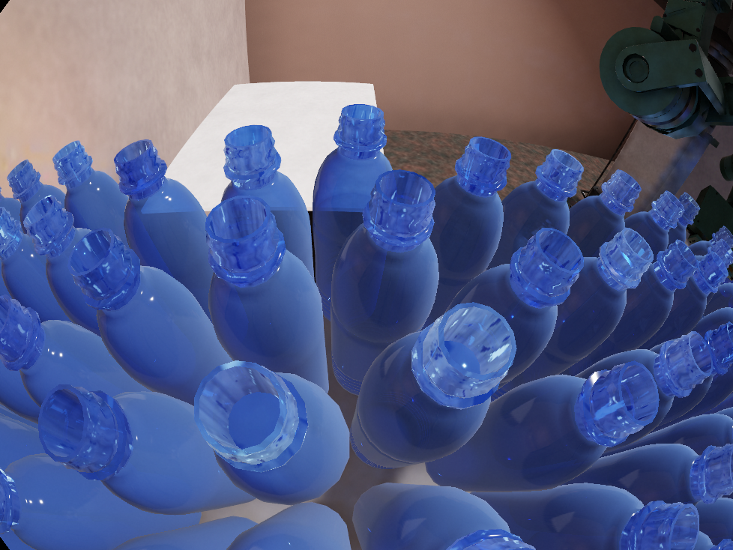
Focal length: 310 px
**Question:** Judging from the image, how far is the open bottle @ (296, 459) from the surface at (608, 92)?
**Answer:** 263 millimeters.

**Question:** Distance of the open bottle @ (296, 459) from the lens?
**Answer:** 84 millimeters.

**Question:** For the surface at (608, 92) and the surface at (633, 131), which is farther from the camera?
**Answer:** The surface at (633, 131).

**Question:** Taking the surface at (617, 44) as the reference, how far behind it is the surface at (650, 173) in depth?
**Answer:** 282 millimeters.

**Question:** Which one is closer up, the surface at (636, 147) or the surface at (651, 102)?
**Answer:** The surface at (651, 102).

